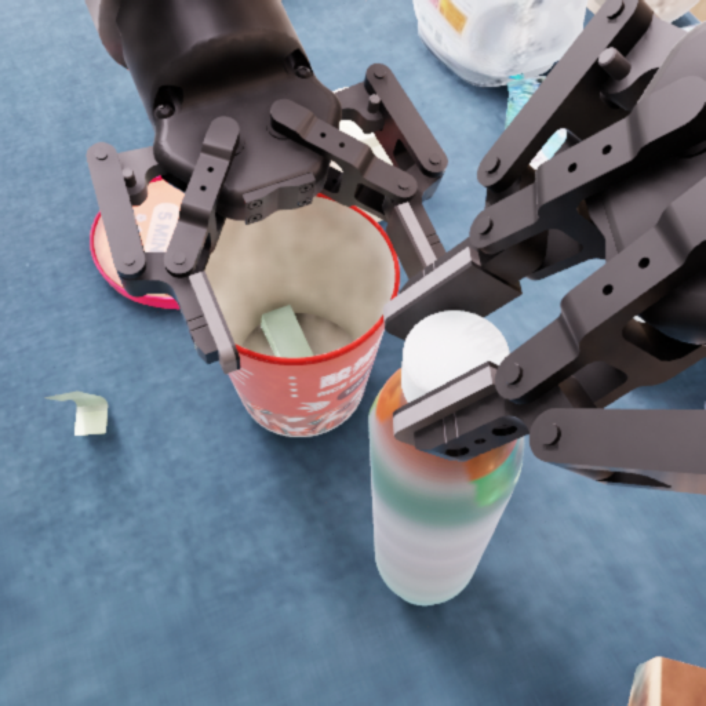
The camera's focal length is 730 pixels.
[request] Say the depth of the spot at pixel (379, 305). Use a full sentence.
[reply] As far as I can tell, the spot at pixel (379, 305) is 16.5 inches from the camera.
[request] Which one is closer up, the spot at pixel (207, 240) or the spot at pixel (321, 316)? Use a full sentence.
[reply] The spot at pixel (207, 240) and the spot at pixel (321, 316) differ in depth, and the closer of them is the spot at pixel (207, 240).
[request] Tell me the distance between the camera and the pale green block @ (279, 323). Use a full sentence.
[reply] The range from the camera to the pale green block @ (279, 323) is 18.5 inches.
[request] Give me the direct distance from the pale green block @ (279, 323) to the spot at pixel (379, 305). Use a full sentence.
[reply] Measured point to point, the pale green block @ (279, 323) and the spot at pixel (379, 305) are 3.2 inches apart.
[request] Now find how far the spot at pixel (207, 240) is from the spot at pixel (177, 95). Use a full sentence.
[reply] Going straight from the spot at pixel (177, 95) to the spot at pixel (207, 240) covers 2.5 inches.
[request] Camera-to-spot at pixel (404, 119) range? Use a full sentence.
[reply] From where the picture was taken, the spot at pixel (404, 119) is about 12.6 inches away.
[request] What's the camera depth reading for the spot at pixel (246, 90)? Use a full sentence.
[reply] The spot at pixel (246, 90) lies at roughly 12.4 inches from the camera.
